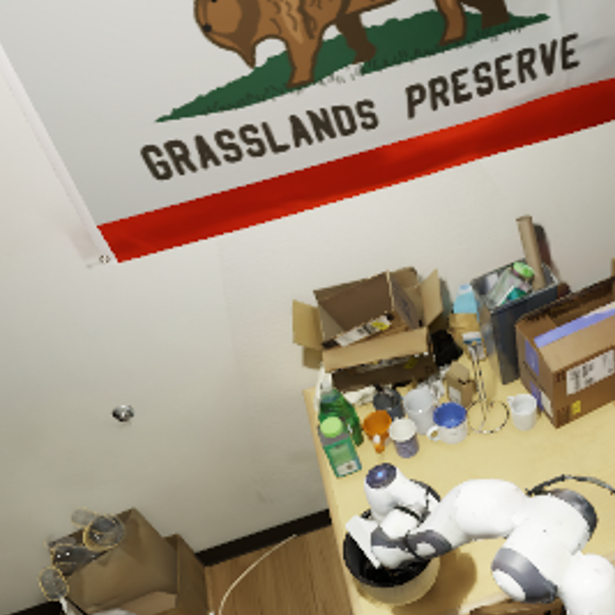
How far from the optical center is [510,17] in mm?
1873

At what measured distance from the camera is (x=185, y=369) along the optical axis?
8.119ft

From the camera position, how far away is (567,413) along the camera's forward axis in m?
2.18

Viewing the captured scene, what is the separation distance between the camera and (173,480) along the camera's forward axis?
2.79 meters

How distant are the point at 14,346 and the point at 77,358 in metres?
0.15

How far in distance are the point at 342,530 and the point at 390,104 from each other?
1.14 metres

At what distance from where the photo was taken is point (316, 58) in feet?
6.18

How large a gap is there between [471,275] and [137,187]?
982mm

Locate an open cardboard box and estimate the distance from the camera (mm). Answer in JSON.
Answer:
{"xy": [360, 316], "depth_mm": 2376}

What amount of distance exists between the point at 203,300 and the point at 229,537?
1161 millimetres

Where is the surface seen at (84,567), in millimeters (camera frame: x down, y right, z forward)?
(859, -705, 2736)

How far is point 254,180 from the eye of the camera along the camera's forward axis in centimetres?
206.4

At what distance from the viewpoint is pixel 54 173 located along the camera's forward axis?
2016 mm

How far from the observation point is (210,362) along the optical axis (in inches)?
97.34

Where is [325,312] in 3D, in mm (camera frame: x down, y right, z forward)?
(19, 66, 2343)
